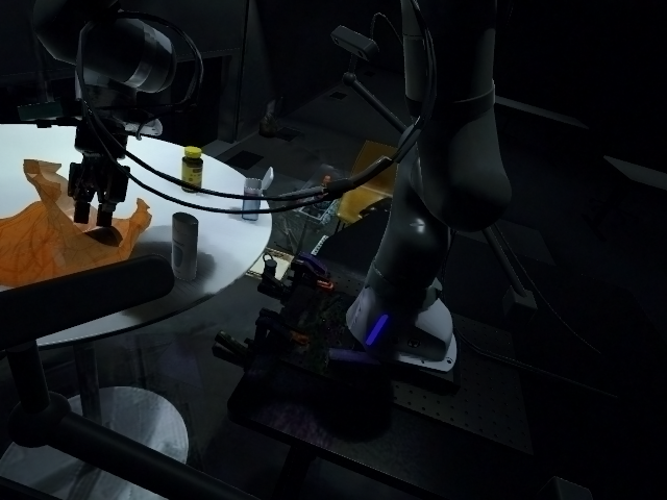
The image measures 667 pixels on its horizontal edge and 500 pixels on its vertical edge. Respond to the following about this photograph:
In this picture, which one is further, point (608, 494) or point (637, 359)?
point (637, 359)

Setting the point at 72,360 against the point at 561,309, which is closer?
the point at 561,309

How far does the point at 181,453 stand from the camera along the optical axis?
142.5cm

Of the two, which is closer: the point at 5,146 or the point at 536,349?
the point at 536,349

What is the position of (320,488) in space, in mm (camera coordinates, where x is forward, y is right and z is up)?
(1446, -49, -897)

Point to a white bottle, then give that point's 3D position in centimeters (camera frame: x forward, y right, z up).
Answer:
[179, 252], at (65.4, -26.2, -0.4)

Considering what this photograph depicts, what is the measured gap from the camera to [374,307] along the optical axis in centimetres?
67.8

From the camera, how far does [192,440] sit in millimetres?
1484

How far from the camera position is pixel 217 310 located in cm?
206.5

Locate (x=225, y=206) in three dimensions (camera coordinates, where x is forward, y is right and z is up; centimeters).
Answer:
(94.5, -26.6, 10.7)

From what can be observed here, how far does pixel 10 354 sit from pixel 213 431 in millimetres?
1508

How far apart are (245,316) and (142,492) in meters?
0.93

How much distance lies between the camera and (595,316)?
41.48 inches

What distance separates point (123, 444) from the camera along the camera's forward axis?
0.26 meters

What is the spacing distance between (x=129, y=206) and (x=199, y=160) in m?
0.19

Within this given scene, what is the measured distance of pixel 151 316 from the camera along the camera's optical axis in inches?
23.44

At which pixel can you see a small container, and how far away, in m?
(258, 185), 0.918 m

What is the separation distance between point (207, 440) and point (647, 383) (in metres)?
1.43

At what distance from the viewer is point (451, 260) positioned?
3.706 ft
